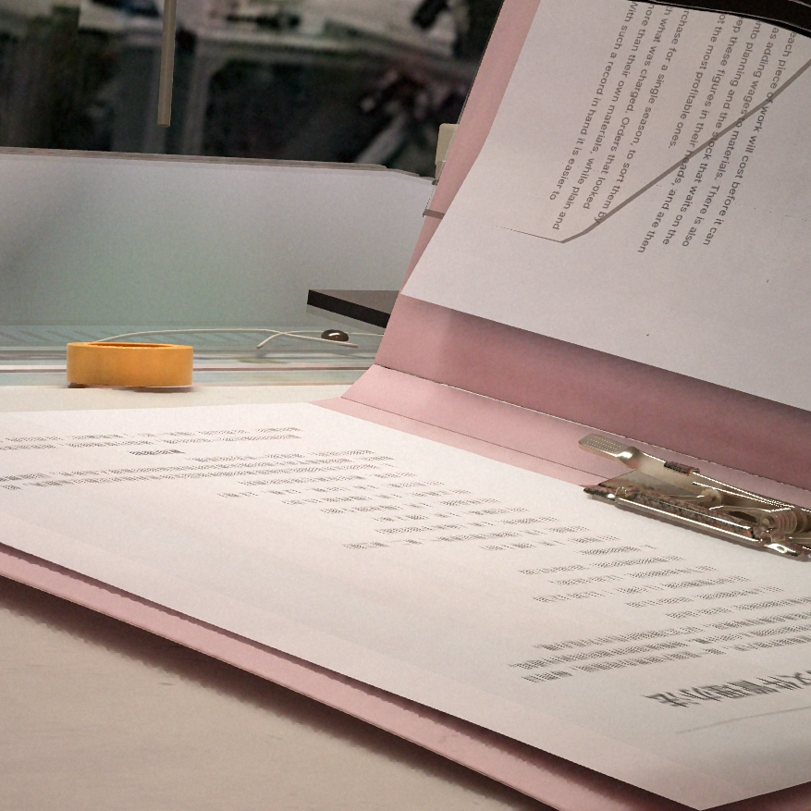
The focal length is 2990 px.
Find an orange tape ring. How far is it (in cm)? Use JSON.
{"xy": [85, 368], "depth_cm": 89.5}
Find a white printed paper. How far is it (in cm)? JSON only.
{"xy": [186, 524], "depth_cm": 67.7}
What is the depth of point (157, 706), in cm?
56.5
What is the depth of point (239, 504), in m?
0.71
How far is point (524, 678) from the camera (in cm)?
58.4
